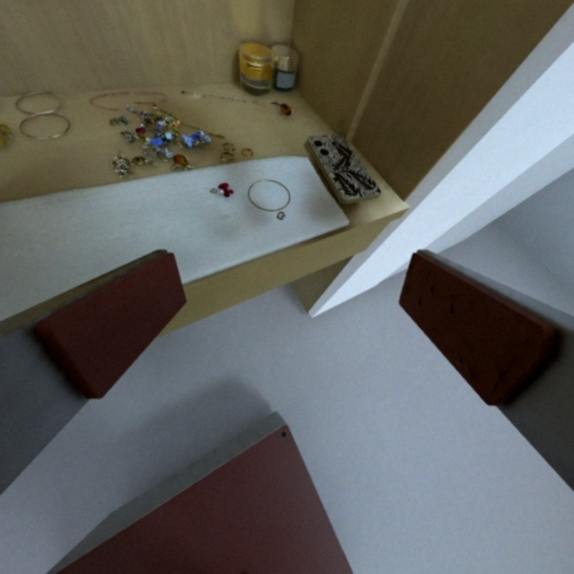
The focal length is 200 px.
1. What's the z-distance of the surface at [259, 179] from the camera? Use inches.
12.3
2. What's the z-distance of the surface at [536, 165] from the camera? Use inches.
21.1
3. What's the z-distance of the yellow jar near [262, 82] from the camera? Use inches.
16.1
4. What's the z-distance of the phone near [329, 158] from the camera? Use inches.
14.3
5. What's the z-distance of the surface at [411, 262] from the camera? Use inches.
2.8
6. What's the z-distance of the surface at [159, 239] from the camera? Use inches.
9.7
